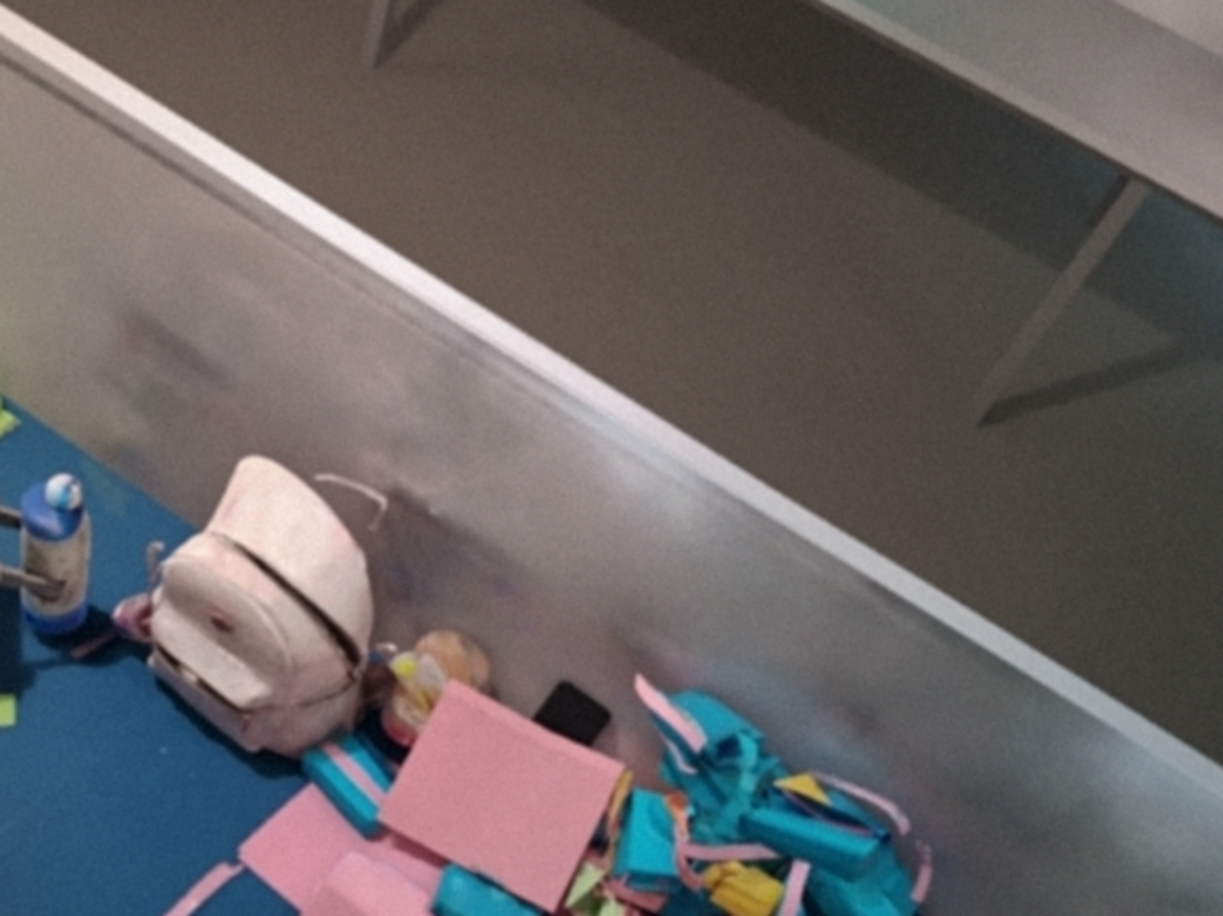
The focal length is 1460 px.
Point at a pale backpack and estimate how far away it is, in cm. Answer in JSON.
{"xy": [274, 553], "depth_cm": 142.7}
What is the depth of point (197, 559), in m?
1.430
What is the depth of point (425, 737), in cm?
153.1
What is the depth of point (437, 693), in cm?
154.2
